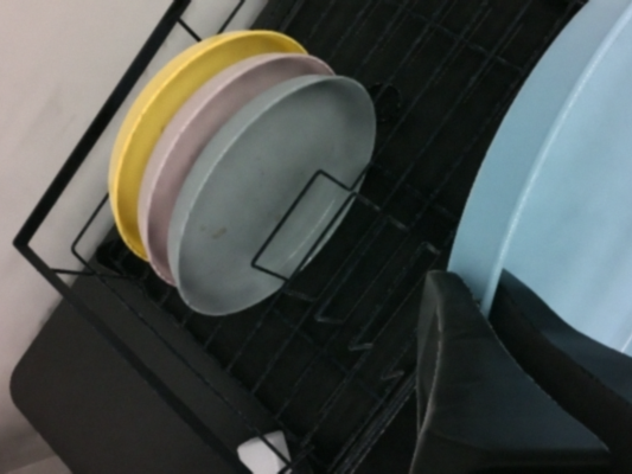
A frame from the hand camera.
The z-distance from the camera to the point at (375, 295) is 15.9 inches.
Measured in 3D, the distance from the point at (2, 324) to the point at (69, 71) is 11.6 inches.
Of the two, the point at (2, 324) and the point at (227, 358), the farther is the point at (2, 324).
Between the point at (306, 268) and the point at (375, 295), the distance is 2.5 inches.
The distance between the lens and the point at (69, 71) is 17.3 inches.
